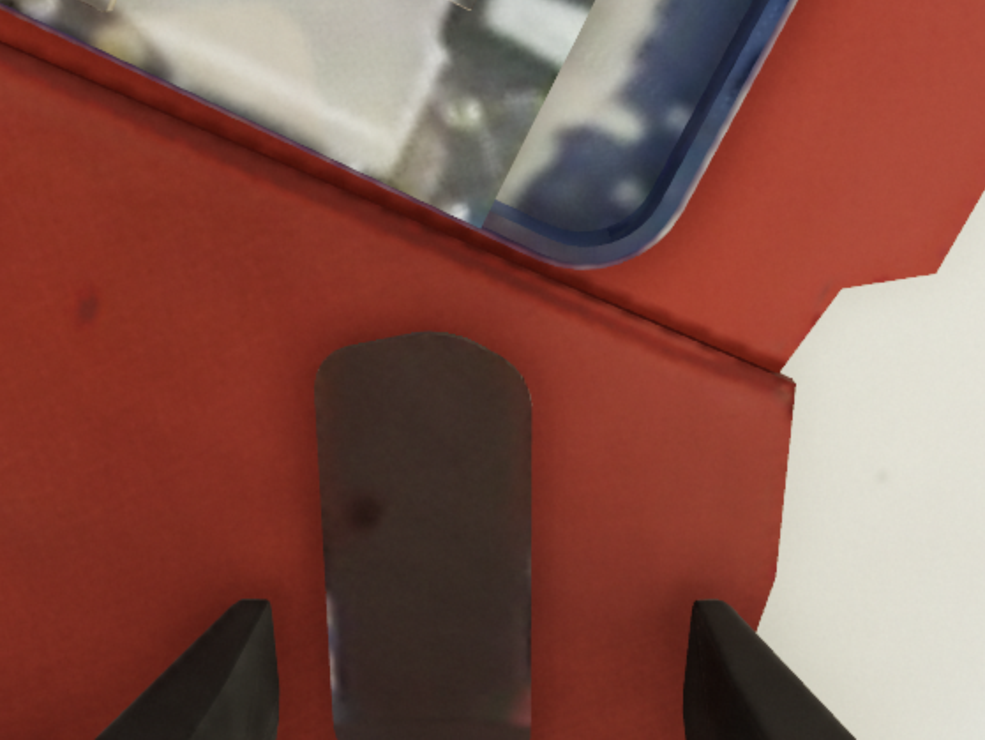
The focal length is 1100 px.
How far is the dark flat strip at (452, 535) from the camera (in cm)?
10.0
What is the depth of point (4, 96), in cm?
9.5
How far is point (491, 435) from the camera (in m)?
0.101
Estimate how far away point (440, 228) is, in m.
0.098
